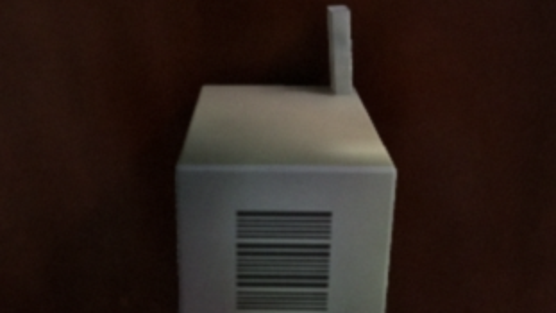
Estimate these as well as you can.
depth to the small white box at pixel (252, 283):
0.123 m
depth reading for the surface at (269, 211):
0.118 m
depth to the surface at (342, 254):
0.121 m
camera range gap the surface at (95, 258) over the surface at (340, 276):
0.066 m
